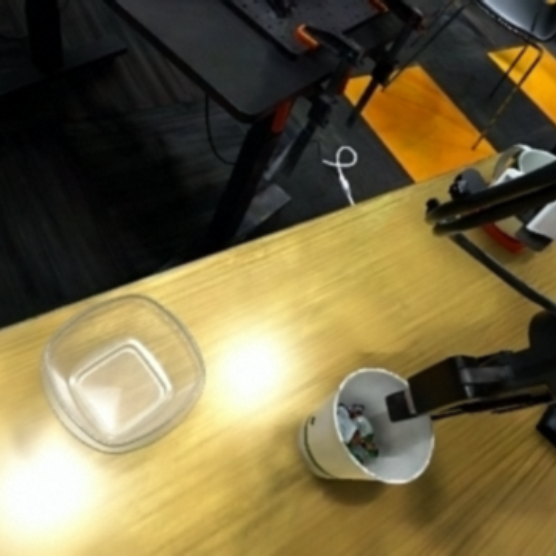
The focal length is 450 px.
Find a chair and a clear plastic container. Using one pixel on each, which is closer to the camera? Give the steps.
Chair: pixel (494, 13), depth: about 168.9 cm
Clear plastic container: pixel (94, 380), depth: about 40.9 cm
Depths: 40.9 < 168.9
Closer to the camera: clear plastic container
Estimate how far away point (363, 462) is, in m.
0.423
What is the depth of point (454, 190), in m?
0.129
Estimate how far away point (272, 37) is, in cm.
64.7
